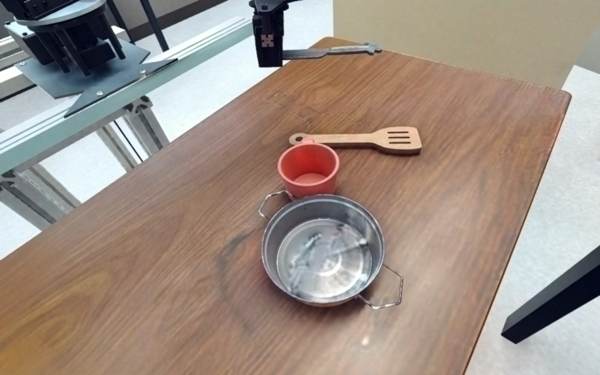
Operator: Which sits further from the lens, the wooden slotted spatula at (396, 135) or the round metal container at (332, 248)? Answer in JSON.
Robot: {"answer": "wooden slotted spatula"}
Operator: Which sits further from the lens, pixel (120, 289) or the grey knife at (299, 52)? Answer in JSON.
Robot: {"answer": "grey knife at (299, 52)"}
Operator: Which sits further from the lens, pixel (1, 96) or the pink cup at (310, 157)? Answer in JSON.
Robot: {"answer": "pixel (1, 96)"}
